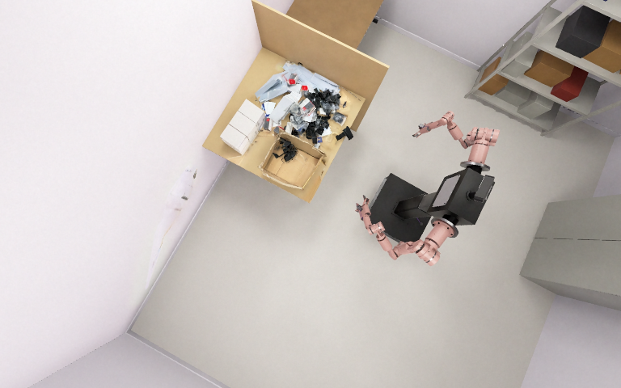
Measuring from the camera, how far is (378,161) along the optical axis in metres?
3.083

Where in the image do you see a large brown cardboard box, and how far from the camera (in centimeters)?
(298,165), 229.1 centimeters

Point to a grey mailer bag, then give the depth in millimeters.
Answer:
[268,91], 2338 millimeters

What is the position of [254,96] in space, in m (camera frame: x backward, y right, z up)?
(-2.380, -0.504, 0.874)

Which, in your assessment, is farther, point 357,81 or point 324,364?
point 324,364

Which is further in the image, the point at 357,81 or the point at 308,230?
the point at 308,230

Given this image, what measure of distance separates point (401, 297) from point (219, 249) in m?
2.052

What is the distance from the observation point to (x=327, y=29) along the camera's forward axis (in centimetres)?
249.6

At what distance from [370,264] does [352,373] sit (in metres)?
1.123

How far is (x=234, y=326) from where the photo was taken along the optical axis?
2808 mm

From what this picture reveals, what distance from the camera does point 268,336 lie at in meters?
2.800

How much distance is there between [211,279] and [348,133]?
82.19 inches

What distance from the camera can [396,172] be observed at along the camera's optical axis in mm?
3069

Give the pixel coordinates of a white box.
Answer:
[244,129]

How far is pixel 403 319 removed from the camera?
284.9 centimetres

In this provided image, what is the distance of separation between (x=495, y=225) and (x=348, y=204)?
167.4 cm

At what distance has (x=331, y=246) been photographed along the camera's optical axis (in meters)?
2.940

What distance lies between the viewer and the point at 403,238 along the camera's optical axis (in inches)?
103.90

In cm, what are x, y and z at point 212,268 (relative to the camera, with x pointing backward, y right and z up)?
(-288.4, -106.7, -81.3)
